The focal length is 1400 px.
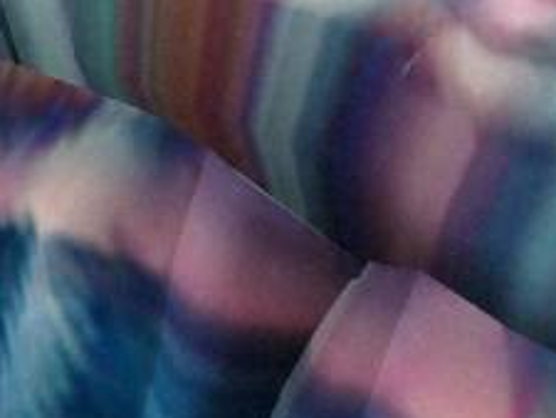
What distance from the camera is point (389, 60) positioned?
0.332ft

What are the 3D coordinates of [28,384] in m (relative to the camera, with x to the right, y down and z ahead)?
(-0.017, 0.012, 0.097)

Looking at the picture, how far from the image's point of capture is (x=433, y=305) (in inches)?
3.41

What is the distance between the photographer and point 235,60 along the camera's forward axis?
0.11m

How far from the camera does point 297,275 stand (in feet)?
0.33

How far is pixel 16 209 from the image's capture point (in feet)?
0.34

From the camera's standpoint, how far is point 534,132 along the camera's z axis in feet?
0.33

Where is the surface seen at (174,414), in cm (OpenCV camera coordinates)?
(-0.7, 1.3, 9.1)

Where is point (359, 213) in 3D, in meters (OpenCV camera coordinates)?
(0.006, 0.000, 0.106)

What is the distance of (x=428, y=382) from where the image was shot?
0.09 meters

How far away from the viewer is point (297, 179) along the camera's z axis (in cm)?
11.0

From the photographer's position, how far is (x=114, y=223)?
95 mm
